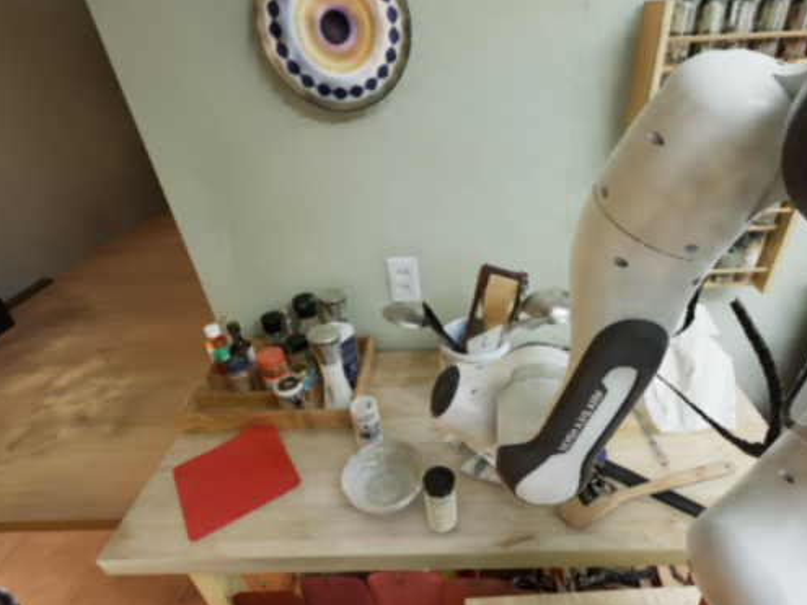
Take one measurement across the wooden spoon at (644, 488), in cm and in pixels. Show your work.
Physical span ≈ 31.8 cm
Edges: (559, 517), (728, 461)
Span in the image = √((728 − 559)² + (517 − 461)²) = 178 px
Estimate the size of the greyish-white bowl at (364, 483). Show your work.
Physical span ≈ 14.4 cm
Edges: (354, 505), (413, 446)
Span in the image = √((413 − 354)² + (505 − 446)²) = 83 px
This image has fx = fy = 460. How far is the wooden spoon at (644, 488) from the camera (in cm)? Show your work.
Distance = focal length × physical span ÷ span in the image = 460 × 31.8 ÷ 178 = 82.2 cm
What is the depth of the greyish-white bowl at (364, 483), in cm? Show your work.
Distance = focal length × physical span ÷ span in the image = 460 × 14.4 ÷ 83 = 79.8 cm
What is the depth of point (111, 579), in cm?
161.8
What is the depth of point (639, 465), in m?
0.842
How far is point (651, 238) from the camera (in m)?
0.310
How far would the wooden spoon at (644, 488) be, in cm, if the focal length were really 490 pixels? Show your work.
Distance = focal length × physical span ÷ span in the image = 490 × 31.8 ÷ 178 = 87.5 cm
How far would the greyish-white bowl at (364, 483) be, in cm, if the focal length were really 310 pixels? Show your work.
Distance = focal length × physical span ÷ span in the image = 310 × 14.4 ÷ 83 = 53.8 cm
